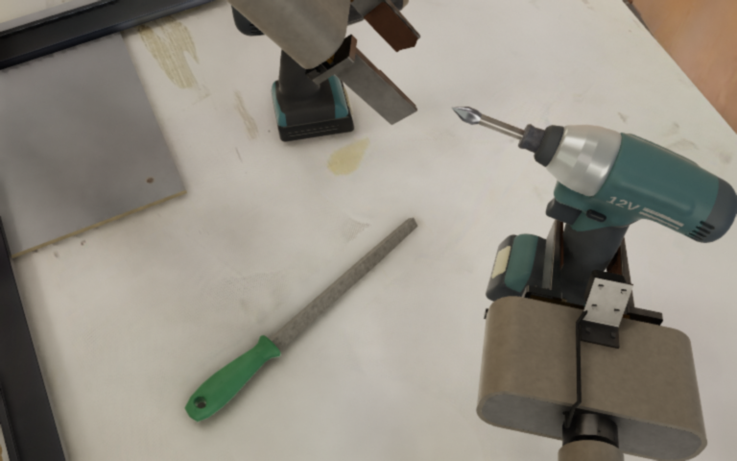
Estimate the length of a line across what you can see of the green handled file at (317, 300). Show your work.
Actual size ≈ 30.5 cm
Edges: (189, 416), (409, 218)
Size in the image = √((409 - 189)² + (416 - 218)²) = 296 px
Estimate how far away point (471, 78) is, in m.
0.957
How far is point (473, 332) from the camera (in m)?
0.788
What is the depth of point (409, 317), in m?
0.797
